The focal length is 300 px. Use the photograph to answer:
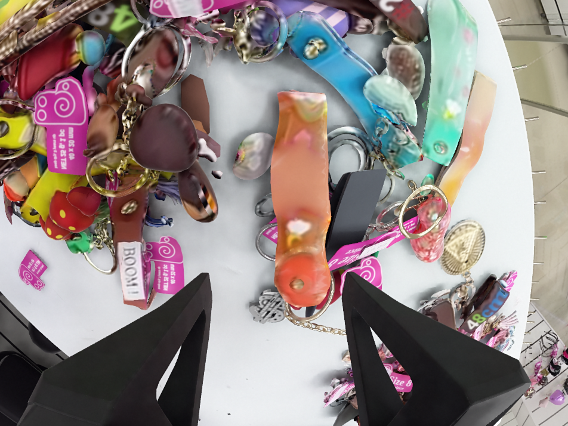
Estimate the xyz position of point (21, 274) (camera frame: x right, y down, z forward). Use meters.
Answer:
(-0.227, 0.054, 0.184)

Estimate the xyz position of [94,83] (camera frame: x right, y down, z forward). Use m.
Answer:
(-0.098, -0.069, 0.123)

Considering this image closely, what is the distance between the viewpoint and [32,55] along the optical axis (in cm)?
7.7

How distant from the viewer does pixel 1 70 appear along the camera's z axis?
2.76 inches

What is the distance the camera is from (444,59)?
0.119 m

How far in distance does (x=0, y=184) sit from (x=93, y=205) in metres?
0.074

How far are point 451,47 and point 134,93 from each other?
0.147m

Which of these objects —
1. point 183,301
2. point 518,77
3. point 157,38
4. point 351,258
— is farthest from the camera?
point 518,77

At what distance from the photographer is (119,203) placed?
13.3cm

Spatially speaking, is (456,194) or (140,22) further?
(456,194)

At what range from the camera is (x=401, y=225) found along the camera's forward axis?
14.5cm

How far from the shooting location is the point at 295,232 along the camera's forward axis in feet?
0.439

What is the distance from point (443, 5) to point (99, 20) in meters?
0.165

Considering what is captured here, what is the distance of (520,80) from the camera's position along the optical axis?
2.740ft

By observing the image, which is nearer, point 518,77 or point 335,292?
point 335,292

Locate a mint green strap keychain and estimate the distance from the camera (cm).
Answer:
[446, 71], 11.9 cm

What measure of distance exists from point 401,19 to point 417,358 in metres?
0.136

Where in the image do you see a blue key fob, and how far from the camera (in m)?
(340,64), 0.116 m

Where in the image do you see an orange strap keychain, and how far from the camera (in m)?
(293, 272), 0.137 m

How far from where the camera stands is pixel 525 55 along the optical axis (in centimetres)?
72.8
